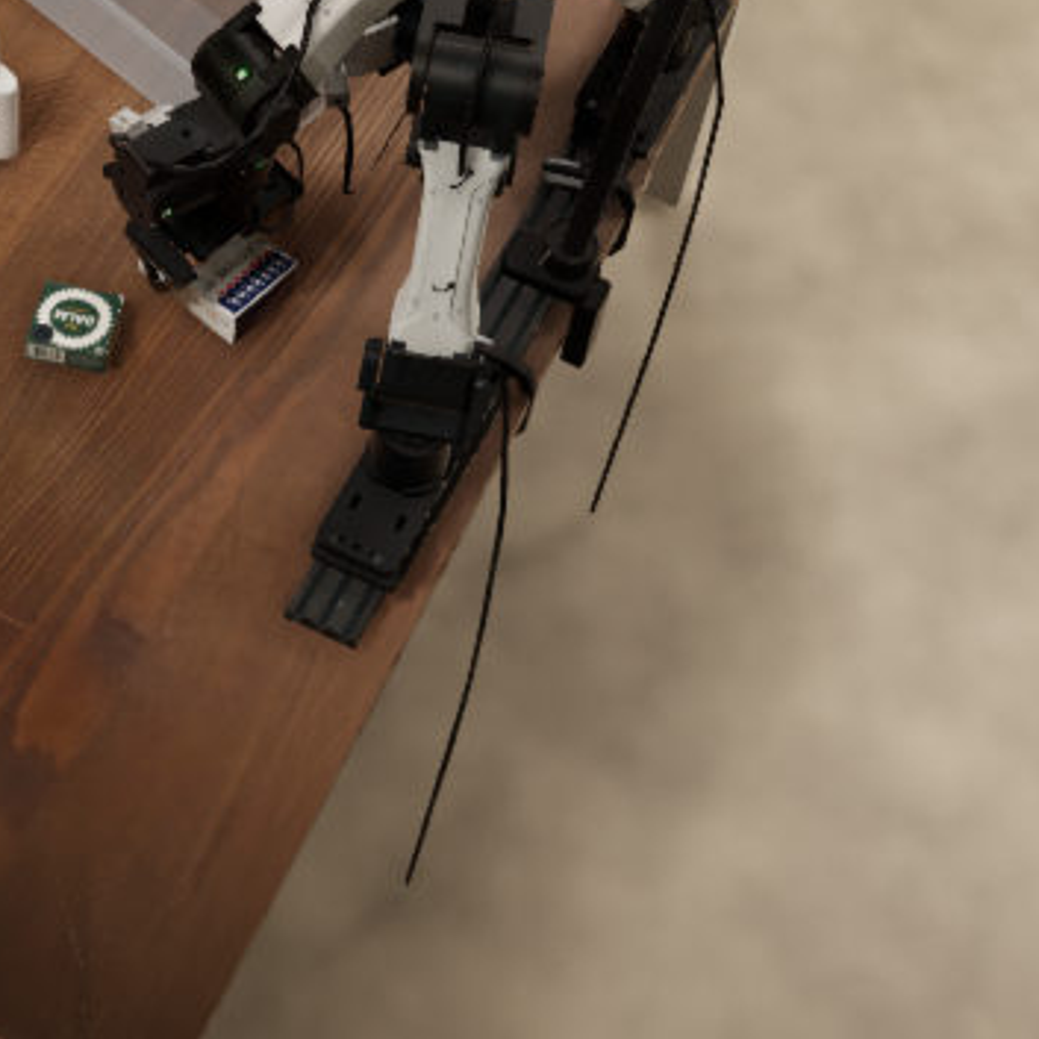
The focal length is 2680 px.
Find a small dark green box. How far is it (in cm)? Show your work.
Pixel: (72, 328)
Edges: (32, 318), (117, 335)
Span in the image = √((117 - 32)² + (335 - 318)²) = 87 px
True span ≈ 6.9 cm
Depth = focal length × true span / span in the image = 2680 × 6.9 / 87 = 212.6 cm
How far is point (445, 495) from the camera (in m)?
2.143
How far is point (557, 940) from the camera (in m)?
2.781
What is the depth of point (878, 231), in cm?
334.5
